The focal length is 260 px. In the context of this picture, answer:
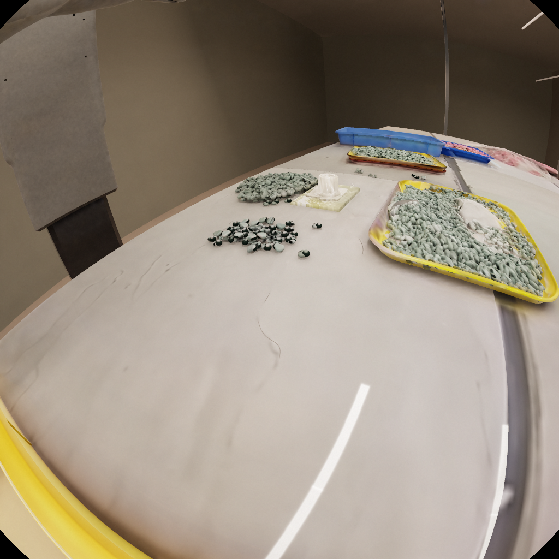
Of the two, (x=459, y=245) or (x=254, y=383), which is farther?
(x=459, y=245)

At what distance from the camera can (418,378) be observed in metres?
0.122

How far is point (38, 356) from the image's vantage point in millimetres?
144

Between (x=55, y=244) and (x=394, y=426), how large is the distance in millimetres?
498

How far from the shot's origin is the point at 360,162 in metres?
0.537

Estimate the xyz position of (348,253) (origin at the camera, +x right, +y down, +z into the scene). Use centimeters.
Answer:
(6.3, -2.4, 22.9)

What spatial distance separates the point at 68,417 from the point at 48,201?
0.341 m

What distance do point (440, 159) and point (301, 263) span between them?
0.762m

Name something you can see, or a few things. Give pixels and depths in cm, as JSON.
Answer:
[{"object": "yellow tray", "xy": [377, 231], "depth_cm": 24.3}]

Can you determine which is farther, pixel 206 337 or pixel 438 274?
pixel 438 274

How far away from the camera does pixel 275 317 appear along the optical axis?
0.171 meters

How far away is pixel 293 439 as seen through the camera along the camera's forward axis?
0.105 metres

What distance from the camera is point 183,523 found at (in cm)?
7.0

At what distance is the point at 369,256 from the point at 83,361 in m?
0.249

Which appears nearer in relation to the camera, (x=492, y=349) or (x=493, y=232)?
(x=492, y=349)

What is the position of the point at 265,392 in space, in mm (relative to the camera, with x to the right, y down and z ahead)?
(-8, 59, 126)

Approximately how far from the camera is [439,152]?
2.171ft

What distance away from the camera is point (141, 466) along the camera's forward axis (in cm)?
9.1
